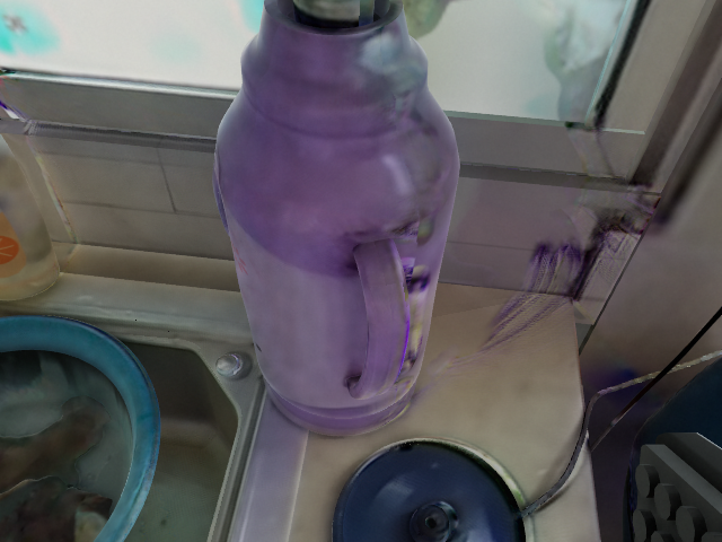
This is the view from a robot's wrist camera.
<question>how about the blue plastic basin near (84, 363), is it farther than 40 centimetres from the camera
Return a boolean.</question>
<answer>True</answer>
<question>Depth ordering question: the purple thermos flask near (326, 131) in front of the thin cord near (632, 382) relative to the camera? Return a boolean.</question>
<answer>True</answer>
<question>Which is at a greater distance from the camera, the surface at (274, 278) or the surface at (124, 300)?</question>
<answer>The surface at (124, 300).</answer>
